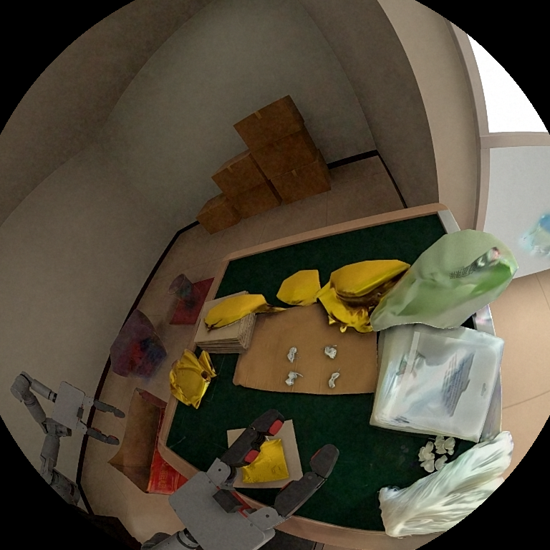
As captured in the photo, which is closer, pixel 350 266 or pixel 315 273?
pixel 350 266

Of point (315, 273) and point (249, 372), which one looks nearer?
point (249, 372)

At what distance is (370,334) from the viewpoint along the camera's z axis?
44.0 cm

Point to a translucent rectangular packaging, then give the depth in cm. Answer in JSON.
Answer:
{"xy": [450, 400], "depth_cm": 23.4}

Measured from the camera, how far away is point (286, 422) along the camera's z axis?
40.7 cm

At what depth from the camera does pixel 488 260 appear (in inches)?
10.74

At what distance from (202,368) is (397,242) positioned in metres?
0.71

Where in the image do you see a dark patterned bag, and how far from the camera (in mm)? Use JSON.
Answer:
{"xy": [140, 330], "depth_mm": 1722}

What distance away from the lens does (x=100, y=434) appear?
0.45 m

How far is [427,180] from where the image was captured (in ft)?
2.20

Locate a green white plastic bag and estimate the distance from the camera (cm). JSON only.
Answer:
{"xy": [478, 268], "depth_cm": 27.4}

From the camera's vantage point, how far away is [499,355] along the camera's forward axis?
21.6cm

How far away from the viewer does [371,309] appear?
45.2 centimetres

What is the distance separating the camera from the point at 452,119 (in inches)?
14.48

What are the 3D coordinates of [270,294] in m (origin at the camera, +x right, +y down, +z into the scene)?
(-0.015, 0.065, 0.699)

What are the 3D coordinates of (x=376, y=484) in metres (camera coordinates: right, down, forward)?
(0.191, 0.395, 0.226)

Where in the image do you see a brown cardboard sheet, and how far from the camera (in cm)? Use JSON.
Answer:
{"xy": [291, 330], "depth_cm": 56.4}

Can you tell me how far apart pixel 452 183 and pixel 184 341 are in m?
2.37

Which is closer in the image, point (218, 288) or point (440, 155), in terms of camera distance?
point (440, 155)

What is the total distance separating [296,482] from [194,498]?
188mm

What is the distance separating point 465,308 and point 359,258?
0.34 meters
